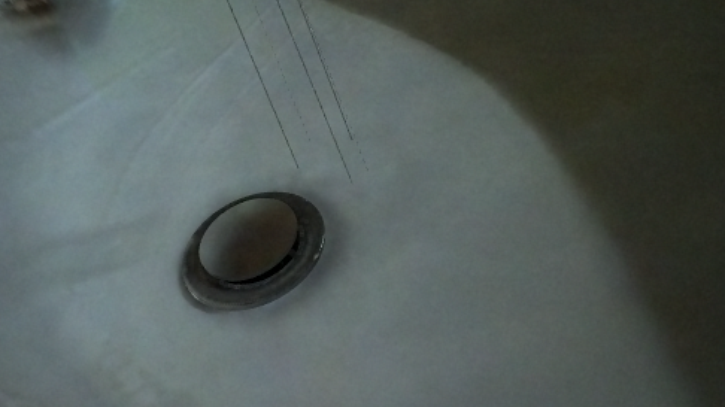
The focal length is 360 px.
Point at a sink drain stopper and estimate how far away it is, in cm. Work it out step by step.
Position in the image: (236, 248)
Endpoints: (202, 266), (296, 219)
Apparent span = sqrt((296 - 202)^2 + (266 - 219)^2) = 105 px
Actual span ≈ 3.8 cm
Distance from the camera = focal length * actual span / apparent span = 360 * 3.8 / 105 = 13.0 cm
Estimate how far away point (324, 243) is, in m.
0.133
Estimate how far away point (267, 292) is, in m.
0.118
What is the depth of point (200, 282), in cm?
12.8
